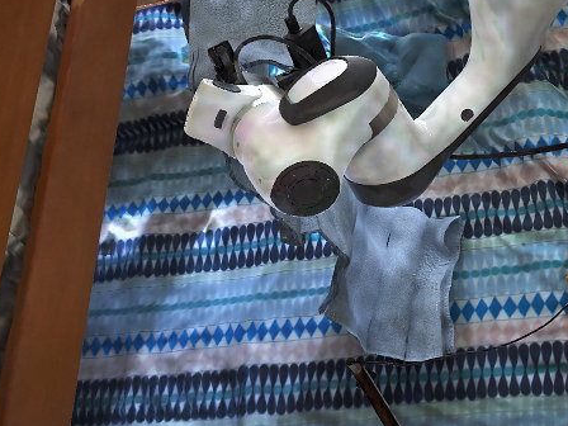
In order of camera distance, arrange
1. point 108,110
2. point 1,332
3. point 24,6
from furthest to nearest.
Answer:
point 108,110 > point 24,6 > point 1,332

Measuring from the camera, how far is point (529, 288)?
196.6 centimetres

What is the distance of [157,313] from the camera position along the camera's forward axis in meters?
2.240

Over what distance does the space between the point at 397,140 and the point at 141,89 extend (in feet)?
4.508

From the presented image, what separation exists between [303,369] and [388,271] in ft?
0.816

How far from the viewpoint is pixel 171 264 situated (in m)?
2.281

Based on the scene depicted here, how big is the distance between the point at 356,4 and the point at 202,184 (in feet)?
1.672

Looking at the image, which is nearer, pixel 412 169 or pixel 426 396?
pixel 412 169

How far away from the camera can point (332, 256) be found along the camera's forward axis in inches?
84.98

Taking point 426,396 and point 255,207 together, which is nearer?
point 426,396

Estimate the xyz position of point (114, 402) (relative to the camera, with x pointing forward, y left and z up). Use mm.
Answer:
(2179, 333, -373)

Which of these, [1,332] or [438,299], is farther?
[438,299]

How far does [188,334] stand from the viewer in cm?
219.1

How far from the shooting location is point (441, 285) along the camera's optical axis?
1.972m

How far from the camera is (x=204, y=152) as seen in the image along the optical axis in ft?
7.851

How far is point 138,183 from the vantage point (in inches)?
94.96

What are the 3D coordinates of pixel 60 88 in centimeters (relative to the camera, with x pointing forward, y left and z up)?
(144.3, 29.2, 16.3)

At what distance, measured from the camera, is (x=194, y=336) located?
2.182m

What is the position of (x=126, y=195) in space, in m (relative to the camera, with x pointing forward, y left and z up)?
(2.408, 0.343, 0.037)

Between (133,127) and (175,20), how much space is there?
0.264m

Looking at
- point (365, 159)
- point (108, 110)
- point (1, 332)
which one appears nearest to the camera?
point (365, 159)

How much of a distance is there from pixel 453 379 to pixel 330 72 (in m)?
0.954

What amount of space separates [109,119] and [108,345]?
82.4 centimetres
